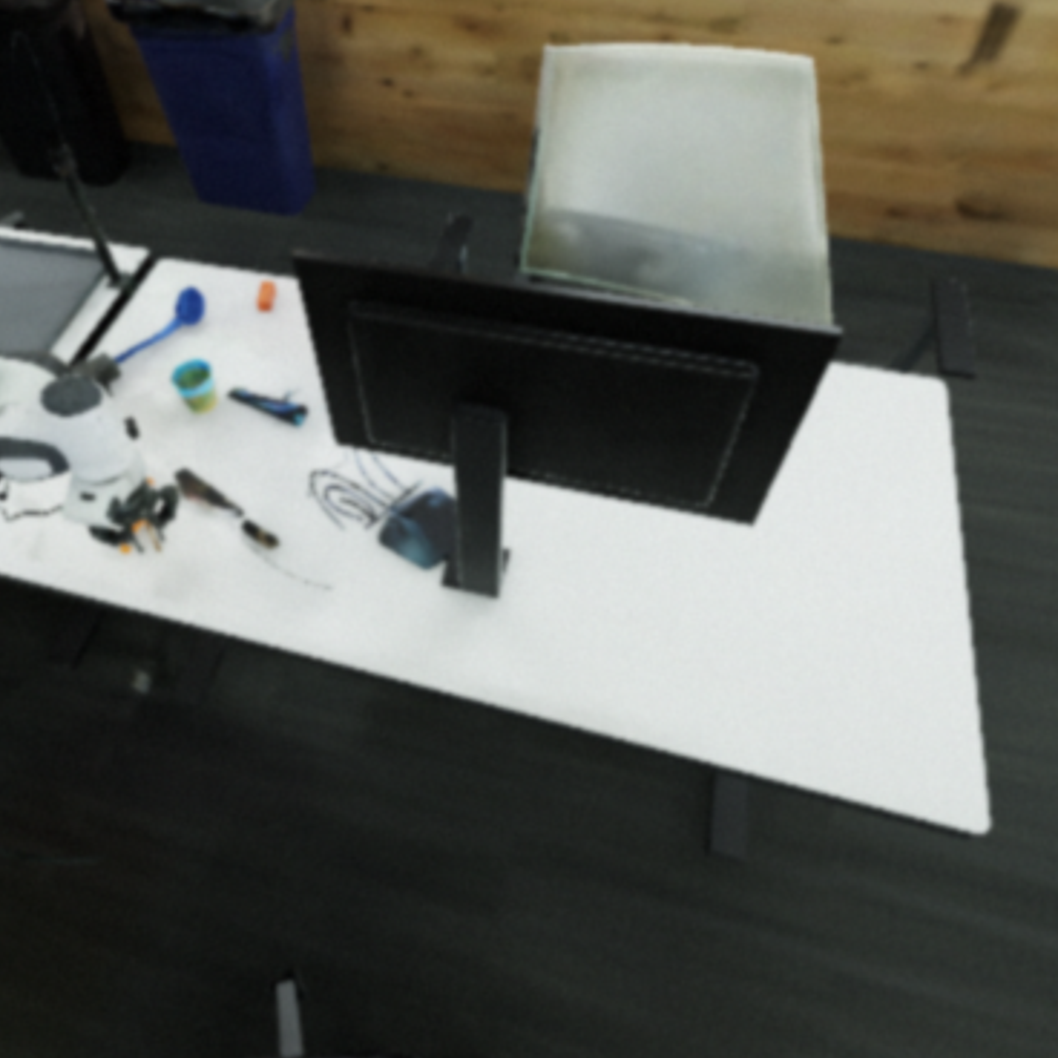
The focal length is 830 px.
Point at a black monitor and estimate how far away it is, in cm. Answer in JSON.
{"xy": [438, 352], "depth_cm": 88.5}
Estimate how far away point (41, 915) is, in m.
1.696
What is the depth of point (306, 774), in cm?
183.3
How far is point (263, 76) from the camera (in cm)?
262.5
